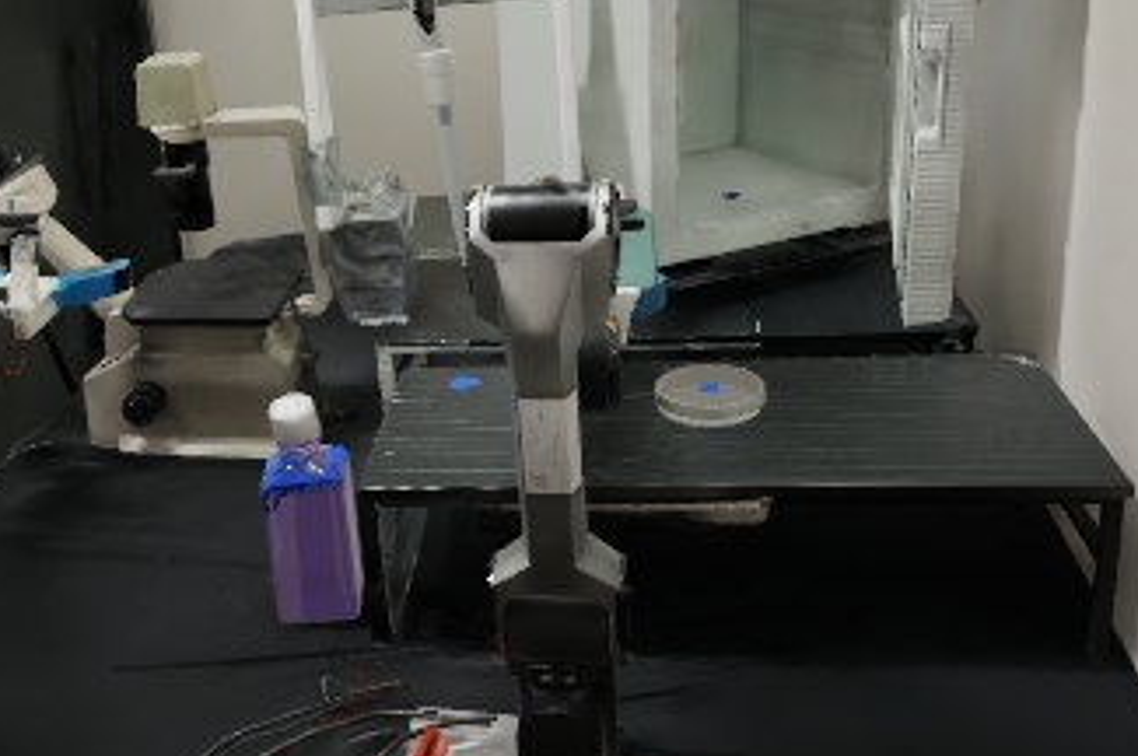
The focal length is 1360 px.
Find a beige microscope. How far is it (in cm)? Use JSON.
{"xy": [218, 316], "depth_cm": 146.3}
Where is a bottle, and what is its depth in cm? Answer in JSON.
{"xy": [320, 526], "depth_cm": 117.9}
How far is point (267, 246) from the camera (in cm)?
230.6
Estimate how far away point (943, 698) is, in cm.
103.4
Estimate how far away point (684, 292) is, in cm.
140.3
